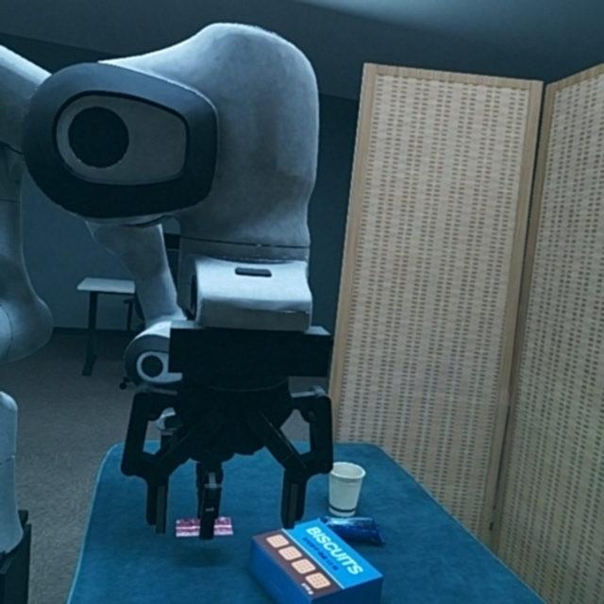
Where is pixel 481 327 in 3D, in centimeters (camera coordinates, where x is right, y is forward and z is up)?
(48.2, 146.0, -7.0)

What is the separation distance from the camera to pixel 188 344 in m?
0.297

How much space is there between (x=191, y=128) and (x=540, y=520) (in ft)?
4.508

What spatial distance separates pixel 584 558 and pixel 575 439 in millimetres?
252

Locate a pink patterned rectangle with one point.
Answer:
[183,524]

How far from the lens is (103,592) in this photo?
77.7 cm

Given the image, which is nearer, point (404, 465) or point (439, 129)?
point (439, 129)

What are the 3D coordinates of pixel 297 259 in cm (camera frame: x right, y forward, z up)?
(-0.3, 34.9, 2.8)

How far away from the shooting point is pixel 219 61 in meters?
0.318

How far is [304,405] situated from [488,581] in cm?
70.5

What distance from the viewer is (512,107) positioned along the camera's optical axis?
1.394 m

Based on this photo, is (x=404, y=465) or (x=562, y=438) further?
(x=404, y=465)

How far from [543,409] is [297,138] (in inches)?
48.81

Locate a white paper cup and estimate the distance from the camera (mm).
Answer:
(341, 496), 1055 mm

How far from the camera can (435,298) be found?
1448mm

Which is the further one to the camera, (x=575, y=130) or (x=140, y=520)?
(x=575, y=130)

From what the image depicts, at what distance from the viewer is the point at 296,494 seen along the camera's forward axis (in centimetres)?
39.6

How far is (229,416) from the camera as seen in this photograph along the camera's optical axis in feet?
1.236

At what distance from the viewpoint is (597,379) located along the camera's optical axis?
1.183 m
